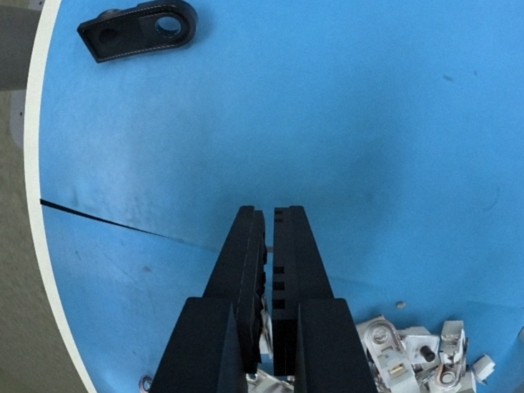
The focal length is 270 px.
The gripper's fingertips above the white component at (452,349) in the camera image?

yes

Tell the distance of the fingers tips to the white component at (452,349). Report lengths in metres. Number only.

0.134

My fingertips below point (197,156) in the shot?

yes

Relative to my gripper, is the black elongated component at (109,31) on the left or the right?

left

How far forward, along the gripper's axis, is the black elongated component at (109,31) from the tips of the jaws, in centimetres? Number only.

3.8

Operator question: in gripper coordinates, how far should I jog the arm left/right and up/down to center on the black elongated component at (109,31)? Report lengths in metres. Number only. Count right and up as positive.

-0.064, 0.070

